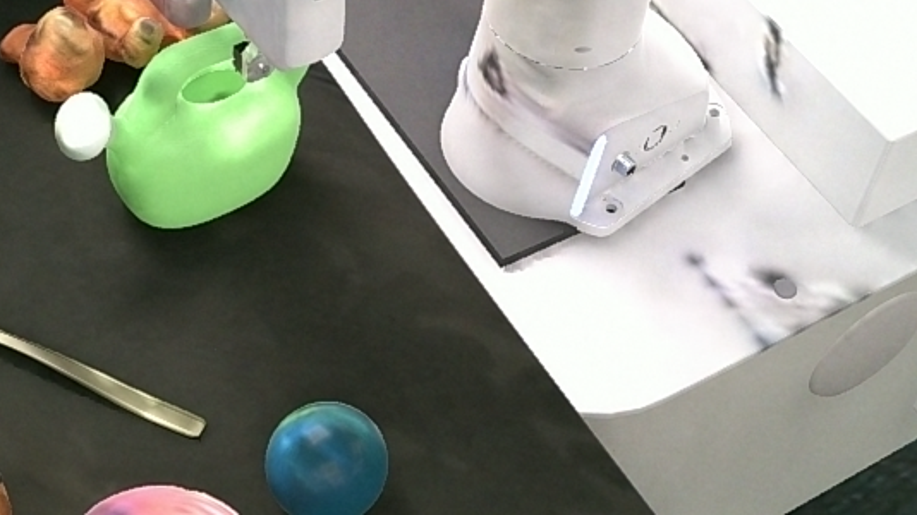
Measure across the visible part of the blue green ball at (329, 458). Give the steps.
Actual span ≈ 6.1 cm
Edges: (266, 458), (387, 458)
Span in pixels = 387 - 266 = 121 px
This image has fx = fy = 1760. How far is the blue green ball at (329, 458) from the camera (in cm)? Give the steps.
Depth = focal length · actual span / span in pixels = 1760 · 6.1 / 121 = 88.7 cm
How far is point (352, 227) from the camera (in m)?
1.055
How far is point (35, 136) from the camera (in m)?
1.071
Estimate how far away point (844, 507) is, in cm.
162.6
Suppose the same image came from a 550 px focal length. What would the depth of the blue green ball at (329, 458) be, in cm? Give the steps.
Depth = focal length · actual span / span in pixels = 550 · 6.1 / 121 = 27.7 cm
